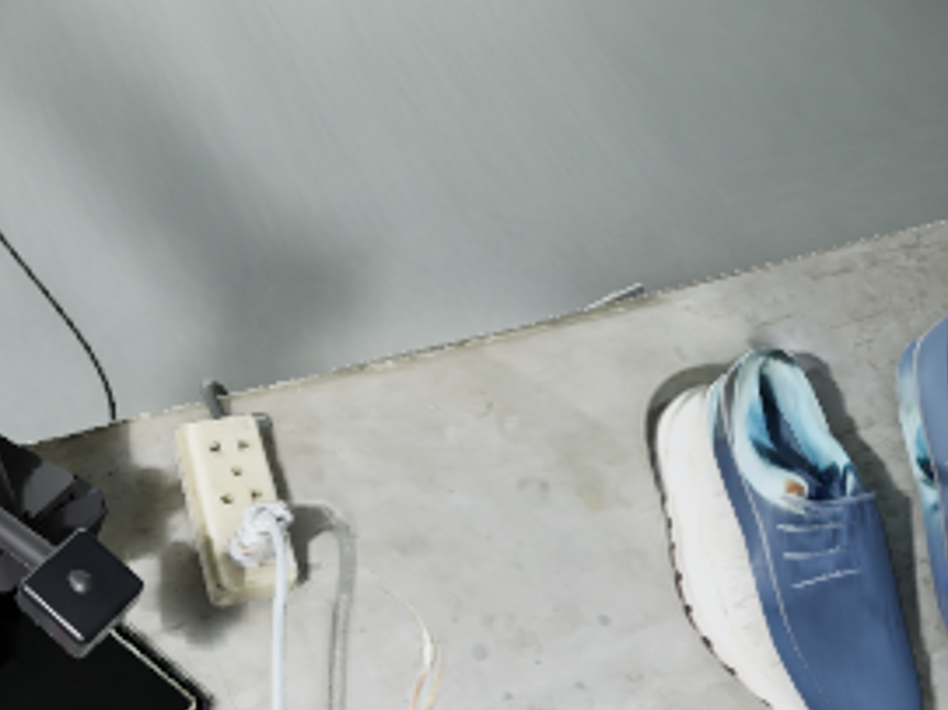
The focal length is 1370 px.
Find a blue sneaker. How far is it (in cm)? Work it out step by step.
Pixel: (781, 466)
Edge pixels: (752, 579), (888, 536)
Size in the image = √((888 - 752)² + (579 - 536)²) = 143 px
Actual size ≈ 8.9 cm
Depth = focal length × actual size / size in the image = 1370 × 8.9 / 143 = 85.3 cm
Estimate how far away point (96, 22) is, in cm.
188.0
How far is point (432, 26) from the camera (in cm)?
203.3
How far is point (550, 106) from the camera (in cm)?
198.2
